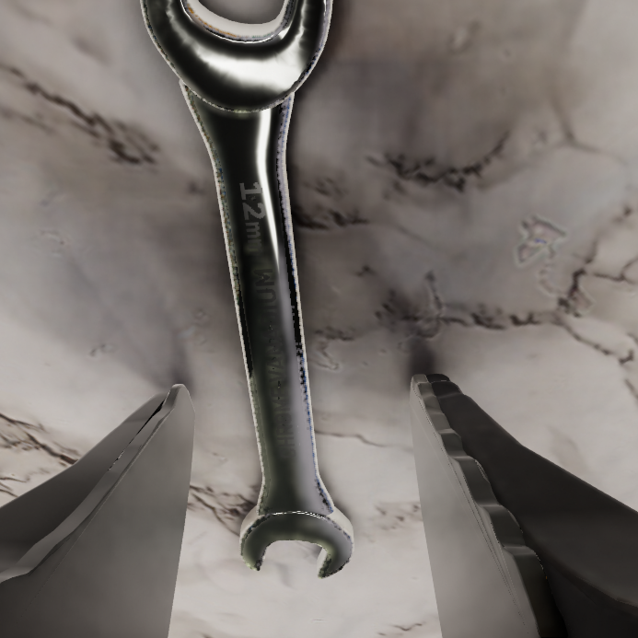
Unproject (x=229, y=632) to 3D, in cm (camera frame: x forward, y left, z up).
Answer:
(21.9, 2.6, -9.2)

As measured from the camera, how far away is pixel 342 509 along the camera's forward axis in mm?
180

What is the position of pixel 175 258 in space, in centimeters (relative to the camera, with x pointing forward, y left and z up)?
(13.0, 2.5, 1.1)

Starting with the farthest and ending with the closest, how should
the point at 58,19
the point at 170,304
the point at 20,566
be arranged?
1. the point at 170,304
2. the point at 58,19
3. the point at 20,566

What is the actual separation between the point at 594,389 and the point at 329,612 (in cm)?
10.6

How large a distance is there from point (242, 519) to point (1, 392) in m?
0.07

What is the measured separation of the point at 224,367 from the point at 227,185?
0.149 ft

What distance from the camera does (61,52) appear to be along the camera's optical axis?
106 mm

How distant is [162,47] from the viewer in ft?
0.33

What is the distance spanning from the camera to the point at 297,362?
140 mm

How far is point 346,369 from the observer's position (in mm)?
149

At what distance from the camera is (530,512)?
0.273 ft

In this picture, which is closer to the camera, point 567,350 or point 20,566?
point 20,566

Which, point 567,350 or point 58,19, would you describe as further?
point 567,350

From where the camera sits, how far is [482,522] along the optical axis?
0.08 metres

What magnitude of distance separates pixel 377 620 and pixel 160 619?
112 mm

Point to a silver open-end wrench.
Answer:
(221, 98)

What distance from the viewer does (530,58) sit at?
0.11 metres
